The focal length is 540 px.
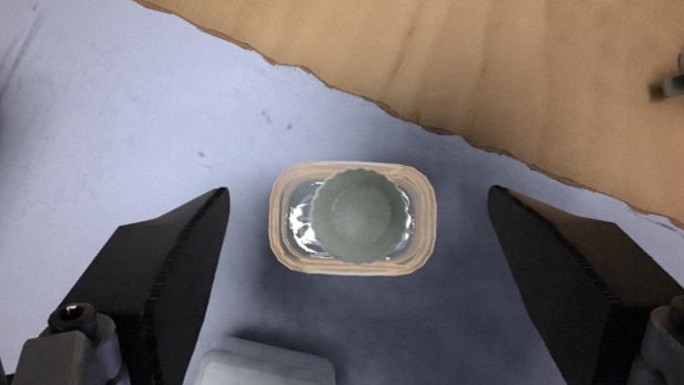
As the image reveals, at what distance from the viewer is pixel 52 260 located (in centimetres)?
16.7

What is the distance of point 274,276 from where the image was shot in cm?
16.8

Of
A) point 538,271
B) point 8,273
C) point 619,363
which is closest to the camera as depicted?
point 619,363

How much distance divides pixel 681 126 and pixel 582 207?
0.045 m

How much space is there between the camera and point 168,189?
169mm

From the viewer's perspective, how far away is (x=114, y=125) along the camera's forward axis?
0.170 meters

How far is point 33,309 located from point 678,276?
0.655 feet

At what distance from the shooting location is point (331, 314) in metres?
0.167

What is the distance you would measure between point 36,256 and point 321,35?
11.2 centimetres

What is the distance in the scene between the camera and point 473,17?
0.178m

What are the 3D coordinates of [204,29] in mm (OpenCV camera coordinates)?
(-44, -52, 173)

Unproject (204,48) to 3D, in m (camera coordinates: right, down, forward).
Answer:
(-0.044, -0.046, 0.173)

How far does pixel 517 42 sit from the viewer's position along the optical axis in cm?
17.8

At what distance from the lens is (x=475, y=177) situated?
0.171m

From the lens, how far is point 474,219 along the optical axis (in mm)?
170

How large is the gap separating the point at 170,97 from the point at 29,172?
4.9 cm

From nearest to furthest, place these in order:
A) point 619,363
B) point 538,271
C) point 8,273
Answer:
point 619,363, point 538,271, point 8,273

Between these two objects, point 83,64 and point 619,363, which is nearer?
point 619,363

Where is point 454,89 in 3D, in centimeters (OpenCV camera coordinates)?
(3.7, -3.4, 17.6)

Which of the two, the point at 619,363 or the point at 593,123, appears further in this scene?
the point at 593,123

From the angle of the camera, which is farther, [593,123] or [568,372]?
[593,123]

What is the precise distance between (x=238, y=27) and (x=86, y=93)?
52 millimetres
